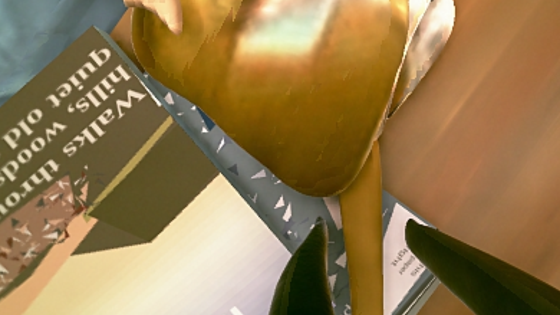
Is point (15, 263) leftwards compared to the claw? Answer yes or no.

yes

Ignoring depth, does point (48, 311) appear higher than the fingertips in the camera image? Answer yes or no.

no

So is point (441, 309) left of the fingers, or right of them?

right

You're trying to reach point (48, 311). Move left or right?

left

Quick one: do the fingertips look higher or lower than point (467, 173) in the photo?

lower

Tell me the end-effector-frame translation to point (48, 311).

229 millimeters to the left; 62 millimeters down; 6 millimeters forward

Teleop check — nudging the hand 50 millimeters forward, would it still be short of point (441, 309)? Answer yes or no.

no

